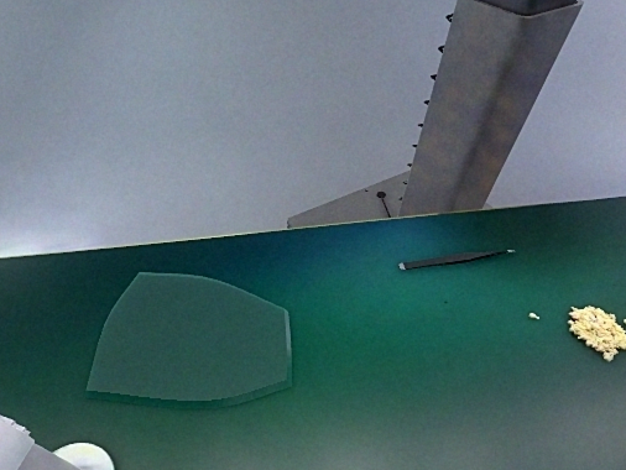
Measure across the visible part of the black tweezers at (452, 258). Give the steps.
True span ~ 12.3 cm
Edge pixels: (399, 267), (505, 251)
Span in pixels = sqrt((505 - 399)**2 + (267 - 251)**2) = 107 px
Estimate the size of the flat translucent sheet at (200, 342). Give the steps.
True span ~ 17.8 cm
Edge pixels: (101, 333), (290, 351)
Span in pixels = sqrt((290 - 101)**2 + (351 - 333)**2) = 190 px
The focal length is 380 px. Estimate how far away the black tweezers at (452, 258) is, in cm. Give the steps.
Distance = focal length * true span / span in pixels = 380 * 12.3 / 107 = 43.7 cm
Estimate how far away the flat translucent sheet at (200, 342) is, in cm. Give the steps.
Distance = focal length * true span / span in pixels = 380 * 17.8 / 190 = 35.6 cm
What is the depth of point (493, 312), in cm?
38.0
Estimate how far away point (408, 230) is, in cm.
45.4
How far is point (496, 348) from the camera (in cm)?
35.6
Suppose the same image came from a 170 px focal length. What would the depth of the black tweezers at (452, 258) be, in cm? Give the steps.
Distance = focal length * true span / span in pixels = 170 * 12.3 / 107 = 19.5 cm
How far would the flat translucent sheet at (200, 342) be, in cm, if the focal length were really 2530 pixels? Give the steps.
Distance = focal length * true span / span in pixels = 2530 * 17.8 / 190 = 237.0 cm
